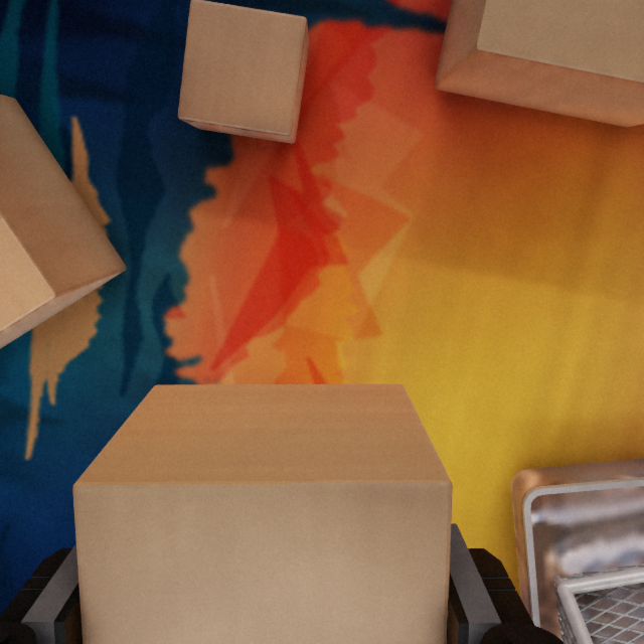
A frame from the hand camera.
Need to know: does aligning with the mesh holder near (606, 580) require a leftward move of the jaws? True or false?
false
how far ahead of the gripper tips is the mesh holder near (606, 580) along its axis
2 inches
